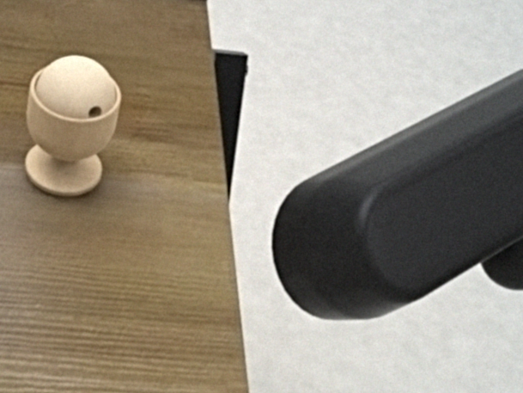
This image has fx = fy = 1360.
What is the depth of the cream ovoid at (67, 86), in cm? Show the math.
Real size: about 4.0 cm
Edges: (37, 82), (115, 93)
Size in pixels = sqrt((115 - 37)^2 + (93 - 82)^2) = 79 px
Depth = focal length * real size / size in pixels = 1360 * 4.0 / 79 = 68.9 cm
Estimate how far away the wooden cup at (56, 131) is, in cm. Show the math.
Real size: about 4.3 cm
Edges: (27, 126), (108, 141)
Size in pixels = sqrt((108 - 27)^2 + (141 - 126)^2) = 82 px
Depth = focal length * real size / size in pixels = 1360 * 4.3 / 82 = 71.3 cm
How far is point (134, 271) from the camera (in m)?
0.72
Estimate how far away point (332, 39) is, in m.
2.11
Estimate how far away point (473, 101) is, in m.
0.28
